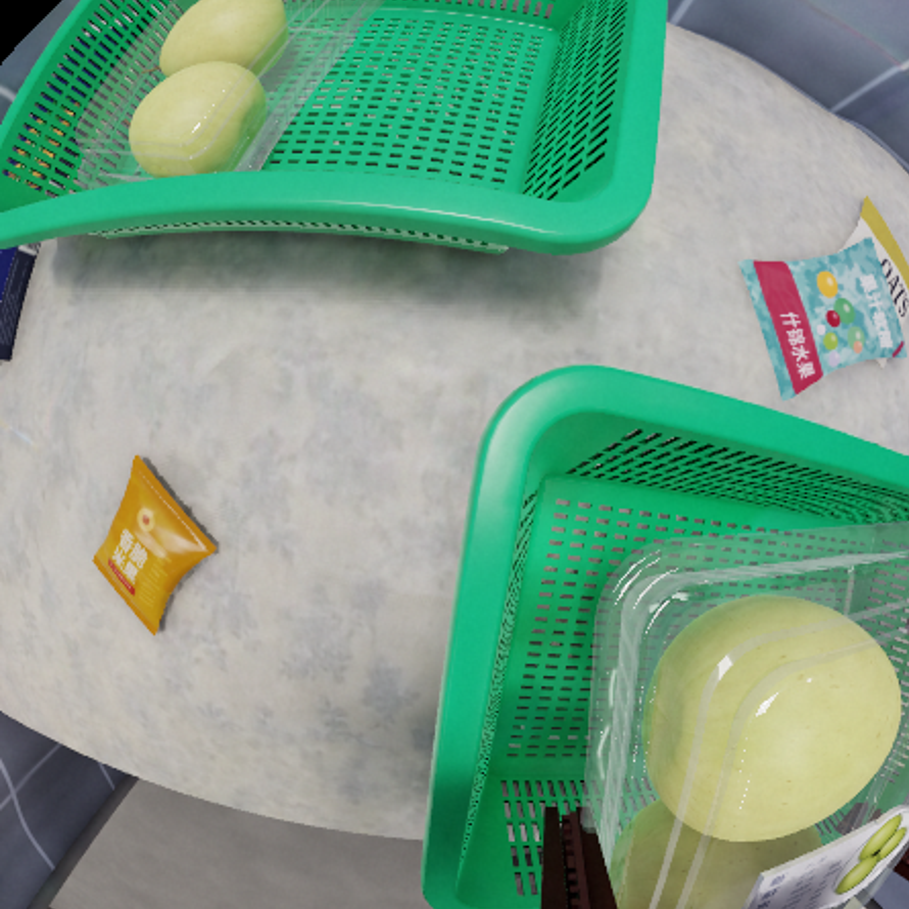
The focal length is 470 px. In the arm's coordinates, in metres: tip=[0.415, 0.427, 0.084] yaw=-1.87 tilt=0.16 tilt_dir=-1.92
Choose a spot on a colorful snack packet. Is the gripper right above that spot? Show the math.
Colorful snack packet: pixel (842, 295)
Going straight down, the gripper lands at: (508, 651)
Offset right in the picture ≈ 0.228 m
Offset up in the picture ≈ 0.215 m
Picture right, in the arm's axes = (cos(yaw), sin(yaw)) = (cos(-1.87), sin(-1.87)) = (-0.295, -0.956)
Picture up, in the arm's axes = (-sin(yaw), cos(yaw)) = (0.956, -0.295)
Move = offset right · picture right + offset up · picture up = 0.228 · (-0.295, -0.956) + 0.215 · (0.956, -0.295) = (0.138, -0.281) m
Goal = tip + move = (0.415, 0.427) + (0.138, -0.281) = (0.553, 0.146) m
Length of the move = √(0.138² + (-0.281)²) = 0.313 m
Lined up (within 0.02 m)? 0.313 ≥ 0.02, so no
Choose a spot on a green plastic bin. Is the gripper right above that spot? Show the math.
Green plastic bin: pixel (552, 160)
Going straight down, the gripper lands at: (508, 651)
Offset right in the picture ≈ 0.017 m
Offset up in the picture ≈ 0.242 m
Picture right, in the arm's axes = (cos(yaw), sin(yaw)) = (cos(-1.87), sin(-1.87)) = (-0.295, -0.956)
Picture up, in the arm's axes = (-sin(yaw), cos(yaw)) = (0.956, -0.295)
Move = offset right · picture right + offset up · picture up = 0.017 · (-0.295, -0.956) + 0.242 · (0.956, -0.295) = (0.226, -0.088) m
Goal = tip + move = (0.415, 0.427) + (0.226, -0.088) = (0.641, 0.339) m
Length of the move = √(0.226² + (-0.088)²) = 0.243 m
Lined up (within 0.02 m)? 0.243 ≥ 0.02, so no
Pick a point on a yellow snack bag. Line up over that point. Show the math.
Yellow snack bag: pixel (154, 536)
Going straight down, the gripper lands at: (508, 651)
Offset right in the picture ≈ -0.193 m
Offset up in the picture ≈ 0.066 m
Picture right, in the arm's axes = (cos(yaw), sin(yaw)) = (cos(-1.87), sin(-1.87)) = (-0.295, -0.956)
Picture up, in the arm's axes = (-sin(yaw), cos(yaw)) = (0.956, -0.295)
Move = offset right · picture right + offset up · picture up = -0.193 · (-0.295, -0.956) + 0.066 · (0.956, -0.295) = (0.120, 0.165) m
Goal = tip + move = (0.415, 0.427) + (0.120, 0.165) = (0.535, 0.592) m
Length of the move = √(0.120² + 0.165²) = 0.204 m
Already lined up (within 0.02 m)? 0.204 ≥ 0.02, so no
